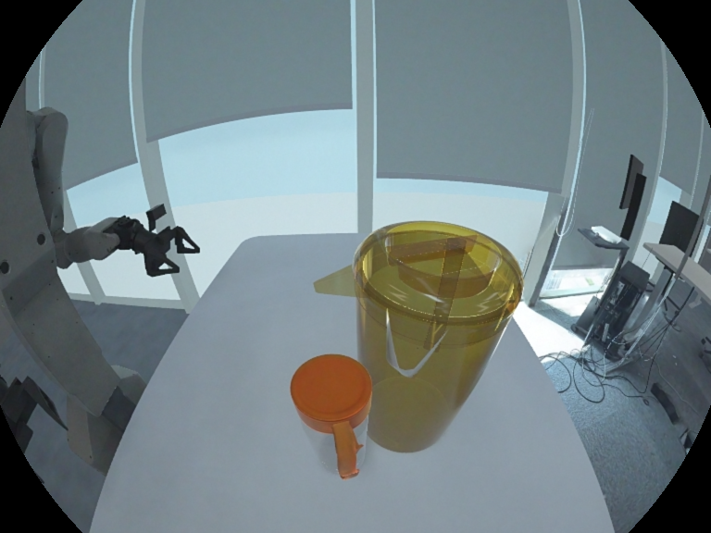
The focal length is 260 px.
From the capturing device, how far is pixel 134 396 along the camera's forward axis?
2.344 feet

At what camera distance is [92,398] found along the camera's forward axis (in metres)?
0.40

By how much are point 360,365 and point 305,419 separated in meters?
0.07

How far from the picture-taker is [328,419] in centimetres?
17.3

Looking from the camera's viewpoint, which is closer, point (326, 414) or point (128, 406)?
point (326, 414)

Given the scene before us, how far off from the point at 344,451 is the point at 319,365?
0.256 ft

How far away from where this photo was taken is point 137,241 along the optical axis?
456 millimetres

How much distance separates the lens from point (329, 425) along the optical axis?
17.7 centimetres

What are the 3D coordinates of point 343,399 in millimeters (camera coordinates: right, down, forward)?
(-9, 105, 189)

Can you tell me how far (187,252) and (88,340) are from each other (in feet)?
1.40

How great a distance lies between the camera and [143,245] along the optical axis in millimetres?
432

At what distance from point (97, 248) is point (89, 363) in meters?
0.33

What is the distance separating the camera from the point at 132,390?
0.71 meters

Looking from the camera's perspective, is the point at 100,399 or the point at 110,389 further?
the point at 110,389

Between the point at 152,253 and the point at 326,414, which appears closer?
the point at 326,414

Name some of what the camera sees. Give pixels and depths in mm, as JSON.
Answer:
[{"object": "yellow water jug", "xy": [402, 408], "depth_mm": 224}, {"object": "orange cup lid", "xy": [343, 393], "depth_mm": 194}, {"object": "yellow jug lid", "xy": [438, 272], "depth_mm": 207}]

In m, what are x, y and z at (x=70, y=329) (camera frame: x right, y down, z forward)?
(-0.746, 0.166, 0.380)

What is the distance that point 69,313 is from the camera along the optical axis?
384 millimetres
